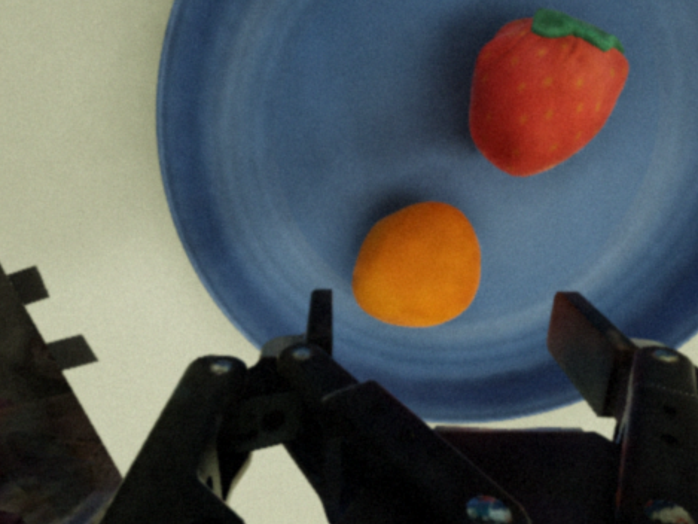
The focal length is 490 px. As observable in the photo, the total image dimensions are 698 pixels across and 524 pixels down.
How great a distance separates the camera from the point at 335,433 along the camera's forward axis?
95 millimetres

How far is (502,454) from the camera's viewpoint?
9.1 centimetres

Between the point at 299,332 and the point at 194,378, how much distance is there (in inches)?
5.45

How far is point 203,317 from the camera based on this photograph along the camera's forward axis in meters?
0.259

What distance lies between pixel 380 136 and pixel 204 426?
0.524 ft

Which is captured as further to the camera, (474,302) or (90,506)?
(90,506)

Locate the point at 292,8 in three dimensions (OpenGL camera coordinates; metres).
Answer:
(-0.023, 0.103, -0.201)

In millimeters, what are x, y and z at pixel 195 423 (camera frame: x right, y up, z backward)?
(-29, -31, -92)

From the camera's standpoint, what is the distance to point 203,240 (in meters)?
0.211

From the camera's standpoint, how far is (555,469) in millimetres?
87

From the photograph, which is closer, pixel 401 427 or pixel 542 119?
pixel 401 427

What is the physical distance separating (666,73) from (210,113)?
19.0cm

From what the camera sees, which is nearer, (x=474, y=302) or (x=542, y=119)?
(x=542, y=119)

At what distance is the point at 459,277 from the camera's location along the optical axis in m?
0.199

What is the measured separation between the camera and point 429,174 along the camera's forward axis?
22.6 cm

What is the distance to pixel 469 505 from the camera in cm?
7.1

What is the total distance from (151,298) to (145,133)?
8.5 centimetres
